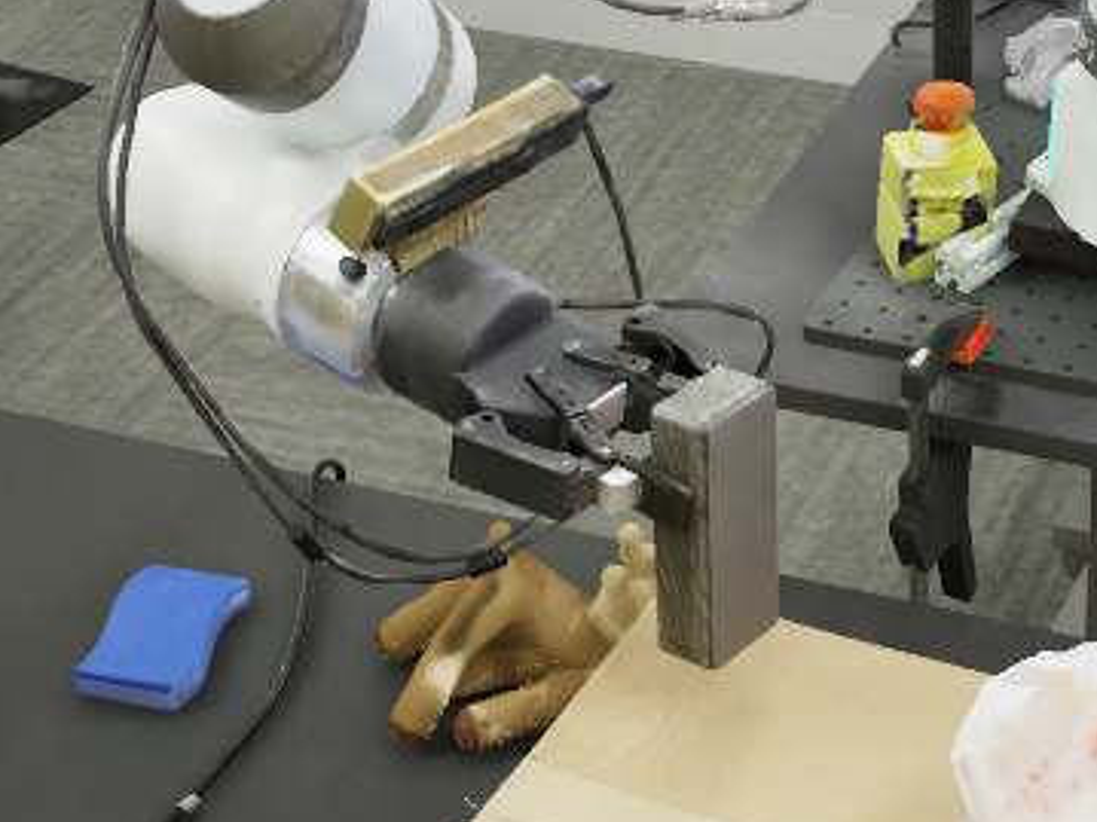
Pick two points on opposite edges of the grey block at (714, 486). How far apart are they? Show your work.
Real span ≈ 13.3 cm
Edges: (712, 369), (718, 668)
Span in pixels = √((718 - 712)² + (668 - 369)²) = 299 px
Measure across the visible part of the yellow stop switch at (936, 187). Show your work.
Real span ≈ 11.9 cm
Edges: (936, 83), (936, 268)
Span in pixels = 268 - 83 = 185 px
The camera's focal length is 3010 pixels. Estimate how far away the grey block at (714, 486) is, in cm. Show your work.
Depth = focal length · real span / span in pixels = 3010 · 13.3 / 299 = 133.9 cm
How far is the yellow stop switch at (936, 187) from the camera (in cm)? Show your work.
Depth = focal length · real span / span in pixels = 3010 · 11.9 / 185 = 193.6 cm
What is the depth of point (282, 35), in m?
1.309
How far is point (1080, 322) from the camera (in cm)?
188.7
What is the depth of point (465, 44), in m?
1.440
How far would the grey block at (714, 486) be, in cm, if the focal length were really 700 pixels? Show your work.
Depth = focal length · real span / span in pixels = 700 · 13.3 / 299 = 31.1 cm
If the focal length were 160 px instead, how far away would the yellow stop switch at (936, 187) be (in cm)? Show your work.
Depth = focal length · real span / span in pixels = 160 · 11.9 / 185 = 10.3 cm
